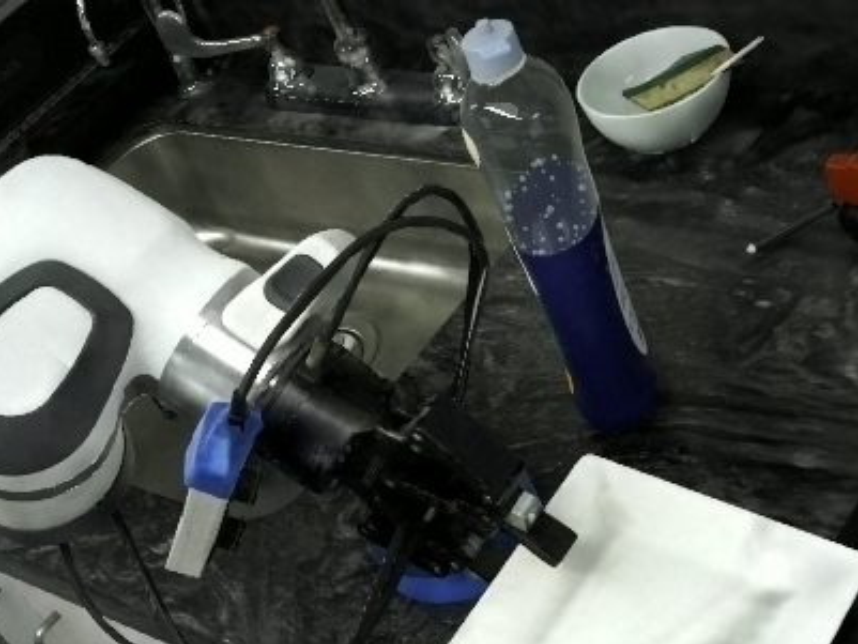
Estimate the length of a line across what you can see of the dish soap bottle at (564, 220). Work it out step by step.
Actual span: about 5.5 cm
Edges: (509, 239), (600, 208)
Apparent span = sqrt((600 - 509)^2 + (239 - 208)^2) = 96 px
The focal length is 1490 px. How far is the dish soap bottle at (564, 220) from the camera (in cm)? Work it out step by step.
Depth = focal length * actual span / apparent span = 1490 * 5.5 / 96 = 85.4 cm
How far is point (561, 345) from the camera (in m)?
0.884
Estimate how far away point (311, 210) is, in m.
1.422
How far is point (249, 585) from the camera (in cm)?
96.1
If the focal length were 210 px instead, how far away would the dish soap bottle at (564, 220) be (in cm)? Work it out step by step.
Depth = focal length * actual span / apparent span = 210 * 5.5 / 96 = 12.0 cm
